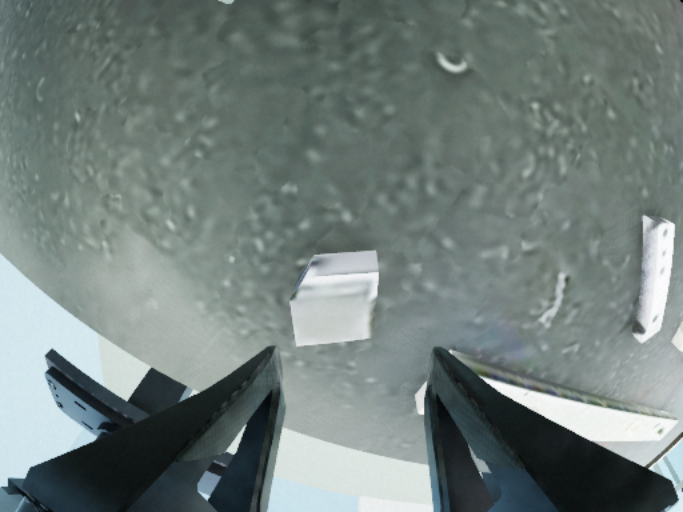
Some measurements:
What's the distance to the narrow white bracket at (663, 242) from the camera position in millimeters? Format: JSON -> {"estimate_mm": 100}
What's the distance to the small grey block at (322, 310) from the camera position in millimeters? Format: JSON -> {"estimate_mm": 116}
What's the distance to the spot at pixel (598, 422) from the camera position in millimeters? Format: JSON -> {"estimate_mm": 160}
